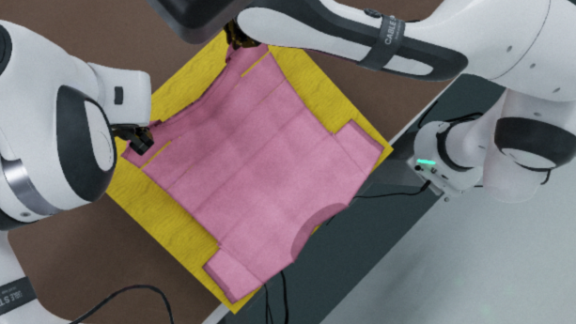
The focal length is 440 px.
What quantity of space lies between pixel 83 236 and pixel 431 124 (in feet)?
2.986

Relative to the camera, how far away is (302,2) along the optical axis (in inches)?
15.86

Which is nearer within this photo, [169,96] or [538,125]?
[538,125]

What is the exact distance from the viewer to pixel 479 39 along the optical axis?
442 millimetres

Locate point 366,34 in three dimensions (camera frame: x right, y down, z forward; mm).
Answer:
(76, -123, 424)

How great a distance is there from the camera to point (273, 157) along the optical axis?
3.042 ft

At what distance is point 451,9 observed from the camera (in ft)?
1.453

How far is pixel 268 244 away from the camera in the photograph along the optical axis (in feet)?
3.044

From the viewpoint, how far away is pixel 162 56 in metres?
0.994

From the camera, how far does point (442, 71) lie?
45.8cm

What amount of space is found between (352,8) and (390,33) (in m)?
0.043

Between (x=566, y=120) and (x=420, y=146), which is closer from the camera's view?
(x=566, y=120)

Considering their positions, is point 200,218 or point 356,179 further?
point 356,179

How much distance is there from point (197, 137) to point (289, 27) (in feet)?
1.469

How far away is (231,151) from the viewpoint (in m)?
0.889

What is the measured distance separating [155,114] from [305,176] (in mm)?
333

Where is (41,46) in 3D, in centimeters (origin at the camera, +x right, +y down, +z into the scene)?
(-22.3, -10.5, 40.3)

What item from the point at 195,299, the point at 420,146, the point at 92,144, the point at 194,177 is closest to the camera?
the point at 92,144

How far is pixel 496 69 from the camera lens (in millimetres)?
476

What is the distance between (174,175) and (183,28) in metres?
0.740

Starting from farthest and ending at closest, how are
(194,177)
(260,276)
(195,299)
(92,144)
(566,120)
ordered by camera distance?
(195,299) > (260,276) > (194,177) > (566,120) > (92,144)

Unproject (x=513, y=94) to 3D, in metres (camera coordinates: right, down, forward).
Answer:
(0.300, -0.090, 0.583)

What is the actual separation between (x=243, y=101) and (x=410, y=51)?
18.25 inches
